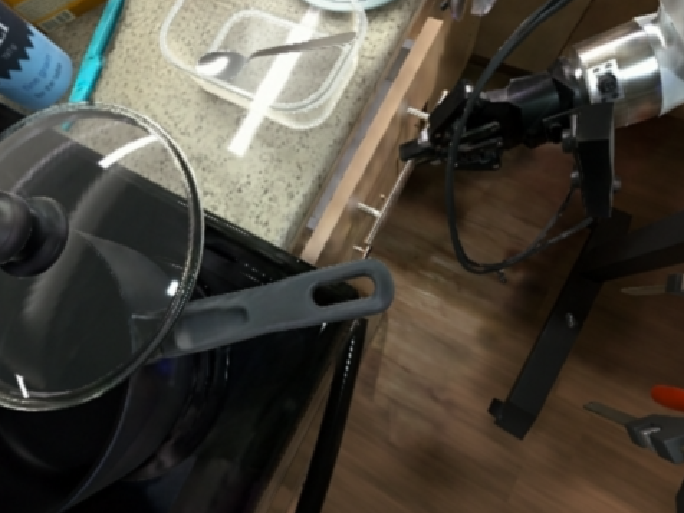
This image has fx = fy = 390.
For this image, determine the depth of the spoon at (214, 63).
A: 819 millimeters B: 405 millimeters C: 575 millimeters
-> B
What's the distance from my viewpoint to the surface at (443, 36)?
A: 407 millimeters B: 729 millimeters
-> B
Checking: how far is the surface at (362, 326) from my camera right now?
A: 539 millimeters B: 1170 millimeters C: 794 millimeters D: 366 millimeters
-> D
How far does the surface at (438, 217) sit from the spoon at (214, 63)?
A: 1589 millimeters B: 925 millimeters
-> B
Which is nearer to us in this shot, the surface at (331, 348) or the surface at (438, 217)?
A: the surface at (331, 348) B: the surface at (438, 217)
-> A
Straight-line distance, the surface at (539, 109) to the surface at (443, 36)?
A: 459 millimeters B: 646 millimeters
-> A
